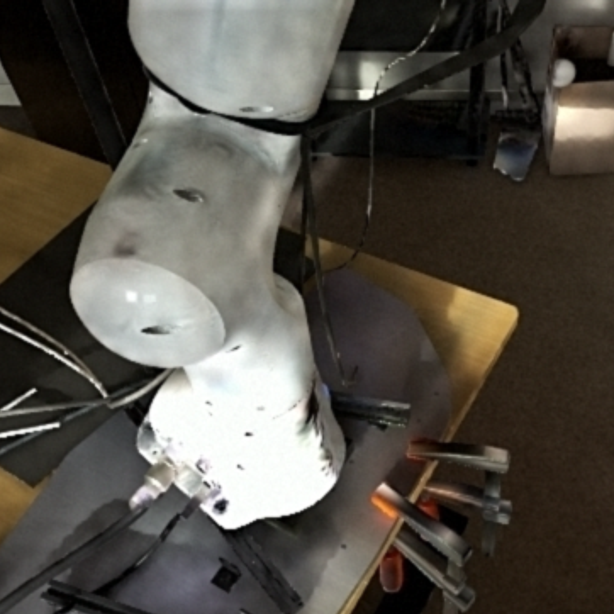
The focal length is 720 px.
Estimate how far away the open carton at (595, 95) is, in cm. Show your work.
Actual span ≈ 42.6 cm
Edges: (595, 25), (595, 172)
Apparent span = 172 − 25 = 147 px
Distance from the camera = focal length × actual span ÷ apparent span = 720 × 42.6 ÷ 147 = 208.7 cm
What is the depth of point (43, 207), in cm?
110.9
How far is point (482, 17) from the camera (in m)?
1.890
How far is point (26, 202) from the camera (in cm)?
112.1
